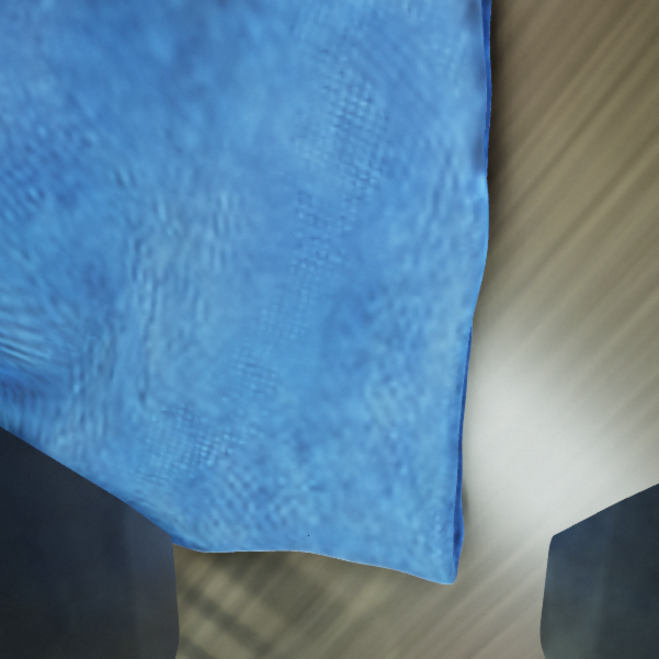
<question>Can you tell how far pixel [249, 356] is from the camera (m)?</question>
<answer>0.138 meters.</answer>
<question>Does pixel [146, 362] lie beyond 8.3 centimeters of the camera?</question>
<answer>Yes.</answer>
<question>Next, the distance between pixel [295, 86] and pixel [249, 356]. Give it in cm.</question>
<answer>4.4 centimeters.</answer>
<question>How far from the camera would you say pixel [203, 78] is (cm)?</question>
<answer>12.4 centimeters.</answer>
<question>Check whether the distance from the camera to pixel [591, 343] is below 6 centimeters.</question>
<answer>No.</answer>
